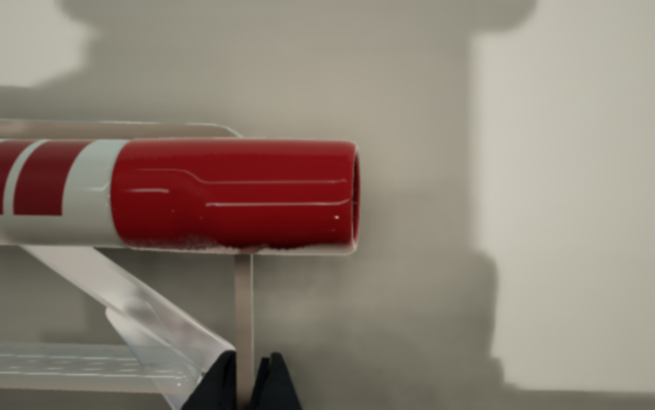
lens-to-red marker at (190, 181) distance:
74mm
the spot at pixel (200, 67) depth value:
108mm
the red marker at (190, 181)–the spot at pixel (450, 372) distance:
72mm
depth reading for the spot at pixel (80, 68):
109mm
